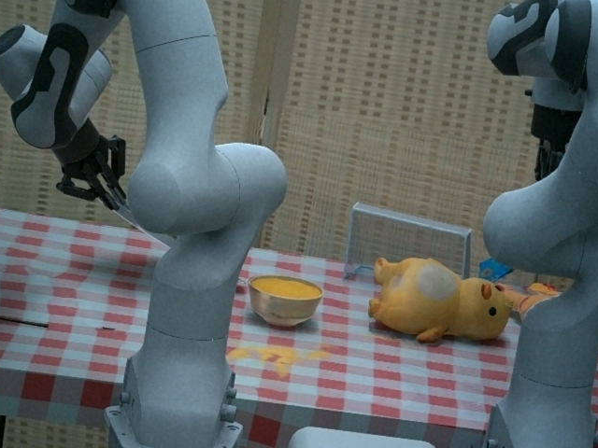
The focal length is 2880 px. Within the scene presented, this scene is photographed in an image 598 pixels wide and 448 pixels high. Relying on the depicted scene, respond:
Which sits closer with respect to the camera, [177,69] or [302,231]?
[177,69]

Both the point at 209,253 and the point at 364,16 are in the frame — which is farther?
the point at 364,16

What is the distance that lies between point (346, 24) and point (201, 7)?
1134 millimetres

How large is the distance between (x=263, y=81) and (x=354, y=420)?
1.009 meters

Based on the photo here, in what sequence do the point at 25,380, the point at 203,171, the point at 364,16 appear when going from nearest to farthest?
1. the point at 203,171
2. the point at 25,380
3. the point at 364,16

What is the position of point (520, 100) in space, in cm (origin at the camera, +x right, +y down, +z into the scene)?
(38.1, -21.3, 494.2)

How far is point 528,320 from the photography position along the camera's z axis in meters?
3.847

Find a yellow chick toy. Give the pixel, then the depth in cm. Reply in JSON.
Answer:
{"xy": [430, 311], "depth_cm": 439.8}

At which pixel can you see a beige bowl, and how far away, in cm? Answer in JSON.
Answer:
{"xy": [299, 308], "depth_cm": 435.4}

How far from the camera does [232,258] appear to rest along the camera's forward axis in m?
3.797

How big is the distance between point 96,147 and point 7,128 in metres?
0.649

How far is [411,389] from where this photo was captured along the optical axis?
4.189m

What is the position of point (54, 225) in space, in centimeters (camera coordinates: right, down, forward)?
(-40.2, 0.2, 473.1)

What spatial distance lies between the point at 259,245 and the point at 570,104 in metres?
1.034

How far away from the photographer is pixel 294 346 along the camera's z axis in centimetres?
430.1

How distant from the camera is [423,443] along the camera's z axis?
388.0cm

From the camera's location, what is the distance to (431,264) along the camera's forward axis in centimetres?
442.9

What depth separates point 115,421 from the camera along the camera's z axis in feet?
12.575

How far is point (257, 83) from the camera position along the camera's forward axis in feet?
16.103
